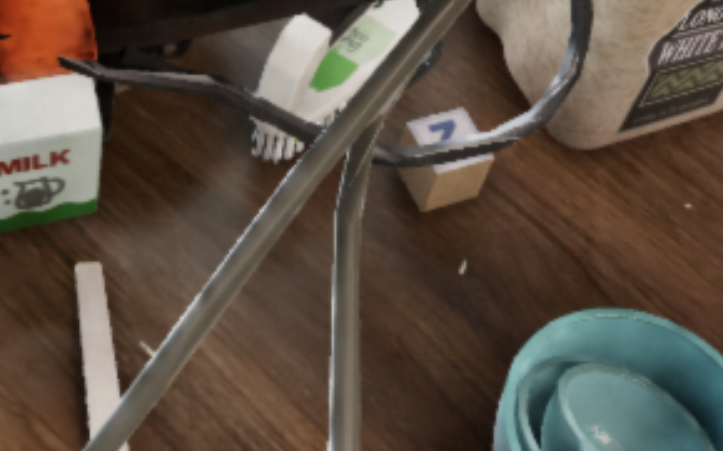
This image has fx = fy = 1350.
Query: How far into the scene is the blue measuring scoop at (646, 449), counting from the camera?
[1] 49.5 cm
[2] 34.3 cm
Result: [1] 49.5 cm
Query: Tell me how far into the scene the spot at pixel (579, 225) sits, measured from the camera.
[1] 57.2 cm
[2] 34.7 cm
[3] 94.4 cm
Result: [1] 57.2 cm
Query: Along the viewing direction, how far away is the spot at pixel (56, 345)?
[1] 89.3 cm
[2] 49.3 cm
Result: [2] 49.3 cm
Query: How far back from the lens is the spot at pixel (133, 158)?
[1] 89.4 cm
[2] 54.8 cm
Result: [2] 54.8 cm
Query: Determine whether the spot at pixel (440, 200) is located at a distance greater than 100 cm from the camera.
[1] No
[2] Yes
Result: [1] No
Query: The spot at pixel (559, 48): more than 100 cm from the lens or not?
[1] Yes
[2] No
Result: [2] No
